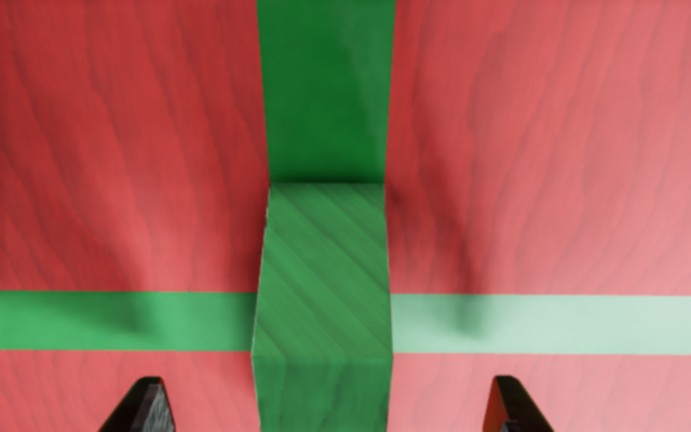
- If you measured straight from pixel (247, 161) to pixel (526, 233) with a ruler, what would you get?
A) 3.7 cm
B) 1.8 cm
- A
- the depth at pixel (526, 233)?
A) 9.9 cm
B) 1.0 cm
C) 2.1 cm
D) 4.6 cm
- A
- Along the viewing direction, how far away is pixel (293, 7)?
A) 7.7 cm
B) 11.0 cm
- A
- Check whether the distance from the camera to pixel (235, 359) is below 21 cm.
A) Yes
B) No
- A
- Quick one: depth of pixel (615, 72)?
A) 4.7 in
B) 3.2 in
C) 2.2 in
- B
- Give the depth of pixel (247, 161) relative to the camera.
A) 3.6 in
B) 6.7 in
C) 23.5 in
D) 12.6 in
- A
